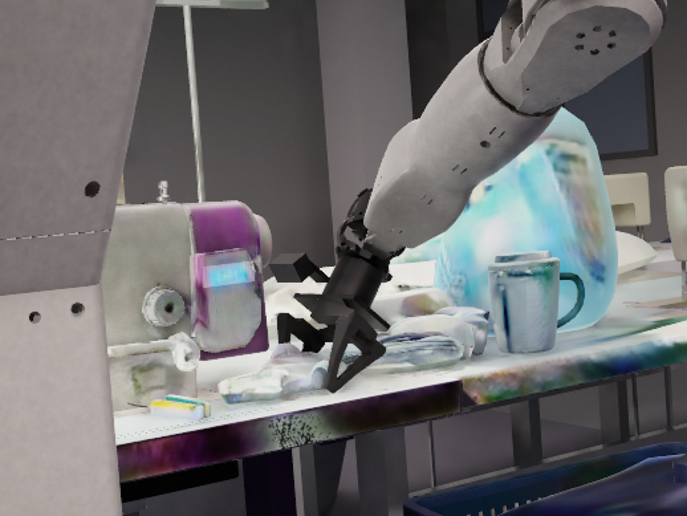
Need depth of pixel [151, 500] from the camera. Use feet. Format: JSON
=> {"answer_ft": 8.6}
Need depth of the gray lidded mug at pixel [520, 304] from the camera. Use feet. Format: JSON
=> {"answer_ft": 4.5}
Need depth of pixel [311, 418] from the camera. Use feet. Format: JSON
=> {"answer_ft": 3.7}
Need depth of pixel [594, 223] from the camera. Use feet. Format: JSON
=> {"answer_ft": 5.1}
Need depth of pixel [430, 365] from the camera. Use feet. Format: JSON
=> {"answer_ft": 4.2}
Need depth of pixel [431, 315] from the camera. Use feet. Format: JSON
=> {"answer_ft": 4.7}
Does pixel [41, 394] lie beyond 3.8 feet of the camera? Format: JSON
=> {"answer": false}
What's the depth to pixel [435, 118]? Use feet. Format: JSON
=> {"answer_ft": 3.6}
